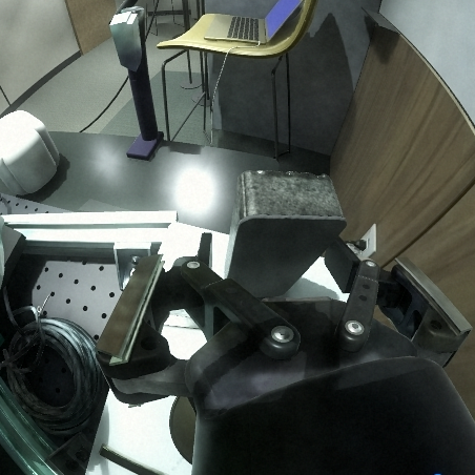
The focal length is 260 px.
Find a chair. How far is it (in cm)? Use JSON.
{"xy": [285, 46], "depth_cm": 58.2}
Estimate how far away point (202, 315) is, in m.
0.117
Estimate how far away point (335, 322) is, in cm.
8.4
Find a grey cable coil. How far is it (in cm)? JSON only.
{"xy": [71, 410], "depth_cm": 17.5}
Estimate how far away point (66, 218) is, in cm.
26.4
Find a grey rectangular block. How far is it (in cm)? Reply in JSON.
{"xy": [263, 255], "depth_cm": 13.8}
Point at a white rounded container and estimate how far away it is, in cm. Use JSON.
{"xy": [17, 132], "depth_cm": 28.7}
